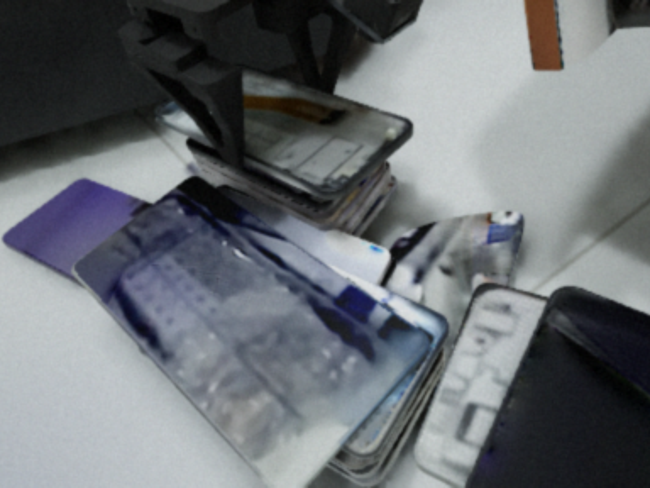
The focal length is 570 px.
<question>From the camera's viewpoint, is the spot at pixel column 310, row 436 closer in than the spot at pixel column 278, row 43?</question>
<answer>yes</answer>
<question>From the camera's viewpoint, is the spot at pixel column 510, row 434 closer in than the wrapped screen near column 259, row 348?</question>
<answer>yes</answer>
<question>From the camera's viewpoint, is the spot at pixel column 219, row 5 closer in than the spot at pixel column 358, row 175?</question>
<answer>yes</answer>
<question>From the camera's viewpoint, is the spot at pixel column 253, row 151 closer in than the spot at pixel column 640, row 370?</question>
<answer>no</answer>
<question>What's the length of the vector from the spot at pixel column 278, row 43 to the wrapped screen near column 259, row 348?</question>
<answer>28.0 cm</answer>
<question>Between the spot at pixel column 358, row 175 and the spot at pixel column 310, row 436, how far is it?</question>
<answer>13.5 cm</answer>
